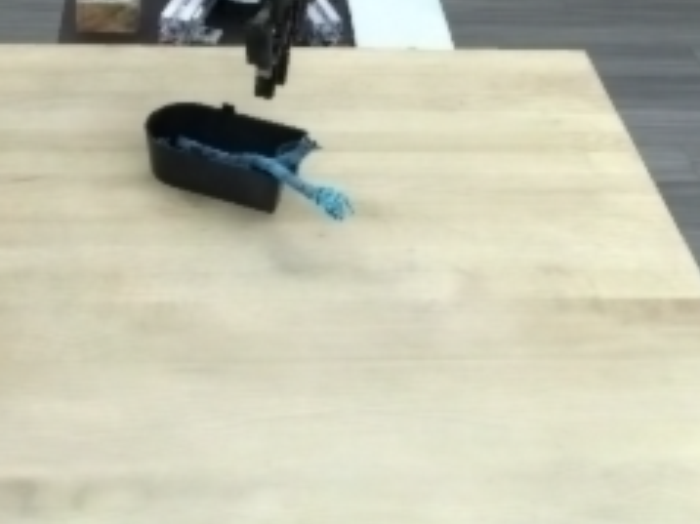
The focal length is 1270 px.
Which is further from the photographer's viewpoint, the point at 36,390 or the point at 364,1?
the point at 364,1

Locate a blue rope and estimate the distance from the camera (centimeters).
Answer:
[317, 197], 128.1 centimeters

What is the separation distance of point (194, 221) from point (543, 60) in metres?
0.577

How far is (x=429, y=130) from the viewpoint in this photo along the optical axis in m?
1.533

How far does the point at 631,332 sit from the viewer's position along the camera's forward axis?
129.4 centimetres

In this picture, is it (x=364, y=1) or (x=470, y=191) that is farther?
(x=364, y=1)

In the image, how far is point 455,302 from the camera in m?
1.301

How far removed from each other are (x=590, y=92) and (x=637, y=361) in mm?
485

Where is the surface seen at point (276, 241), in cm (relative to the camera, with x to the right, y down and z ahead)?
(-7.7, -2.2, 134.7)

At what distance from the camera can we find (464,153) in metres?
1.503

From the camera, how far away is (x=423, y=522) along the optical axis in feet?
3.571

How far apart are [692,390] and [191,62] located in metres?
0.736

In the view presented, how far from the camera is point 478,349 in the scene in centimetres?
125.3

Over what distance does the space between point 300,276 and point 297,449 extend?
0.229 m

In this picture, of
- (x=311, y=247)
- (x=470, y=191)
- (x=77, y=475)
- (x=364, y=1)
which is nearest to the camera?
(x=77, y=475)

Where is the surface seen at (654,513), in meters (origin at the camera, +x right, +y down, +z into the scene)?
(0.257, 0.212, 1.122)

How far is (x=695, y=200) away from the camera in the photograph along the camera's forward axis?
2941mm

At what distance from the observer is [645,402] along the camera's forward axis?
122.2cm
